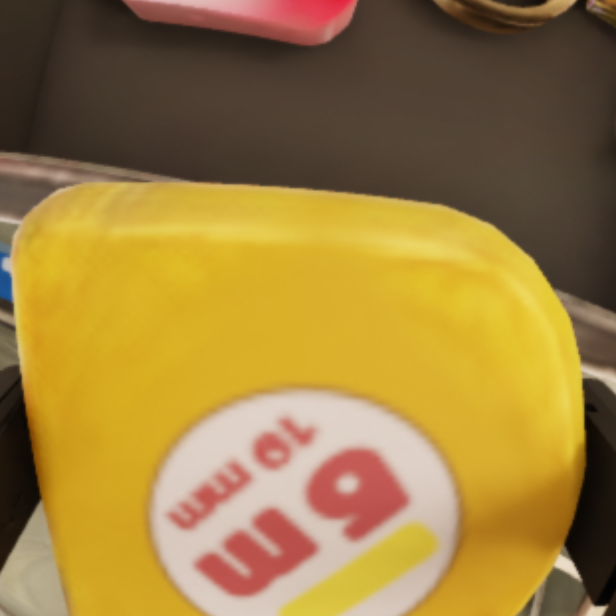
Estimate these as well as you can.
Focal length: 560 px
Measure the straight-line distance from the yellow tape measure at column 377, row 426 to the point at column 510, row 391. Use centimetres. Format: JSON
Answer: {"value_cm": 1.4}
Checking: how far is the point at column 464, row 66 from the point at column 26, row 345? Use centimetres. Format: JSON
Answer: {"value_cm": 25.7}
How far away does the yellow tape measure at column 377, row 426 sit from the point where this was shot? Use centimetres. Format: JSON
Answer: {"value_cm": 5.4}
